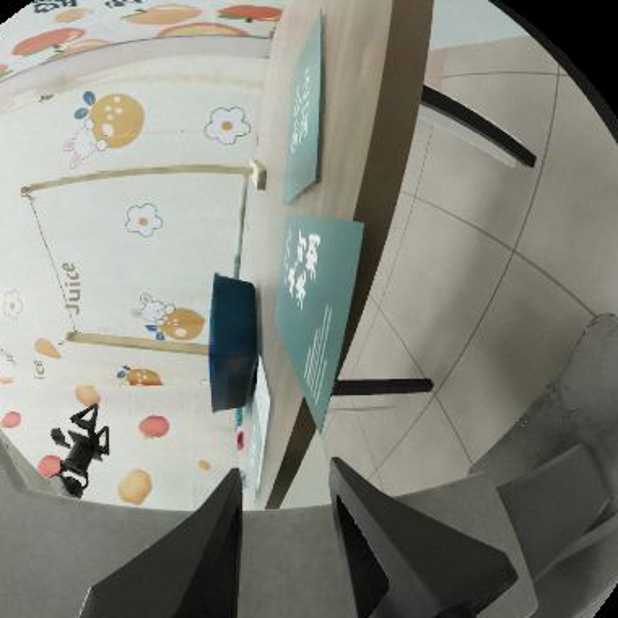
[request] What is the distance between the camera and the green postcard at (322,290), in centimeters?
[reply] 13.8
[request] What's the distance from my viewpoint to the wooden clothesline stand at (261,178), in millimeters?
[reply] 374
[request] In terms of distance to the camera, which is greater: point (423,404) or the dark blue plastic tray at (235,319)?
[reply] point (423,404)
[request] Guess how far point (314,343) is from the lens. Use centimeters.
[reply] 14.5
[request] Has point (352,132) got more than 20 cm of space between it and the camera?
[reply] no
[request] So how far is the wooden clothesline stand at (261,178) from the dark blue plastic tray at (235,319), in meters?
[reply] 0.200
